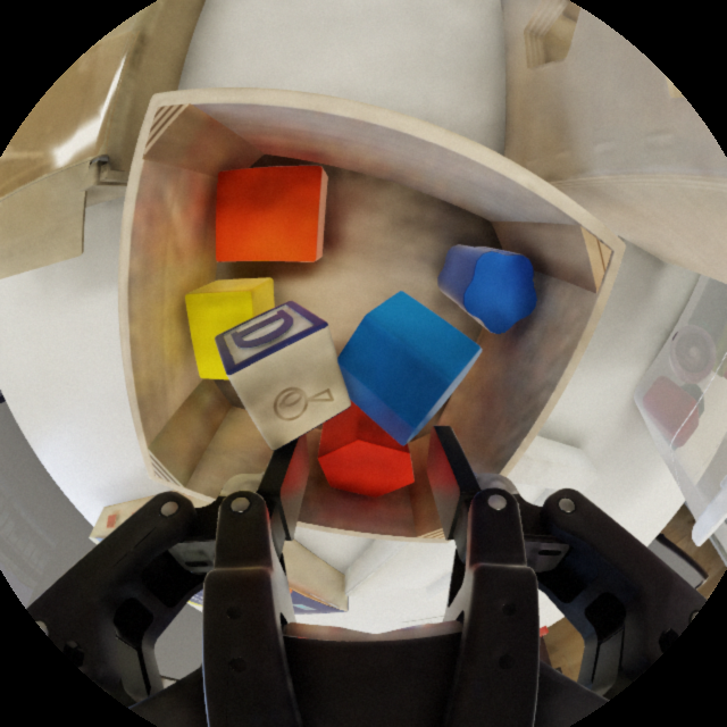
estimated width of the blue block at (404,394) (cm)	3.2
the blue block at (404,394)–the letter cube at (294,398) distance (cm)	3.0
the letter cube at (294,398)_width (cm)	2.9
